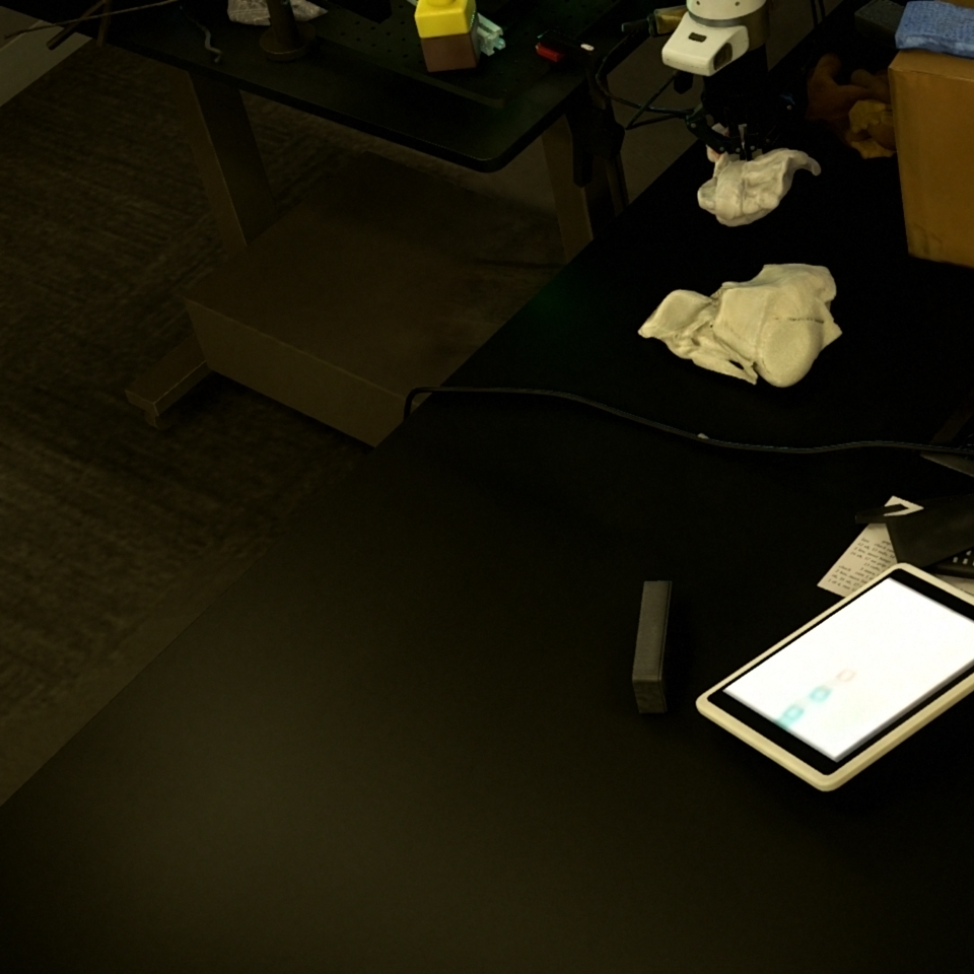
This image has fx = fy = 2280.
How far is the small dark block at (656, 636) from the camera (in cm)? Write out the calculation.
Real span ≈ 13.4 cm
Edge pixels: (648, 713), (663, 581)
Span in the image = √((663 − 648)² + (713 − 581)²) = 133 px
Distance from the camera = focal length × real span ÷ span in the image = 2280 × 13.4 ÷ 133 = 229.7 cm
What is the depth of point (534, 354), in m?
2.568
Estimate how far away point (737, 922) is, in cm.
198.8
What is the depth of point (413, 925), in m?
2.035
